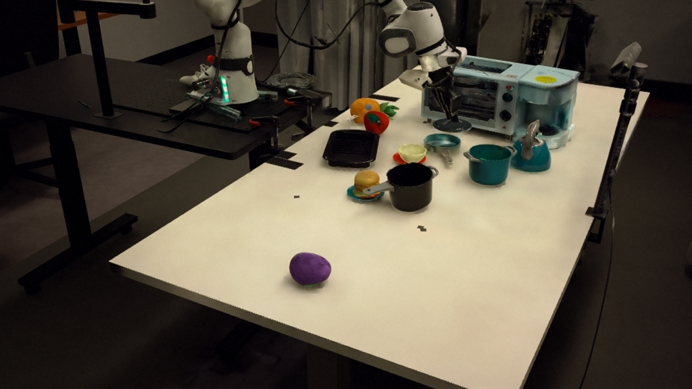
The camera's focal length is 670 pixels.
From this vantage point, how far off is the black ridged baking tray at <347, 153>? Round it. Write numbers in words.
Two hundred three centimetres.

State how much farther from the camera the teal kettle at <528, 161> is than the purple egg-shaped toy at <301, 263>. Round it. Write numbers in words.
Fifty-one centimetres.

Along the viewing direction, how far away is the black saucepan at <405, 188>? Round it. Write numbers in words.
One hundred sixty-five centimetres.

Estimate the extra distance from the camera to the red toy apple at <378, 119> compared with the teal pot at <495, 163>. Round it. Write numbers in words.
Thirty-four centimetres.

Which is farther out, the spot at pixel <337, 263> or the dark round lid at <446, 127>?
The dark round lid at <446, 127>.

How far back from the lens is the spot at pixel <192, 144>? Round it. Write numbers in words.
One hundred ninety-five centimetres.

Estimate depth: the spot at pixel <465, 144>. Round it. Write numbers in words.
Two hundred nine centimetres.

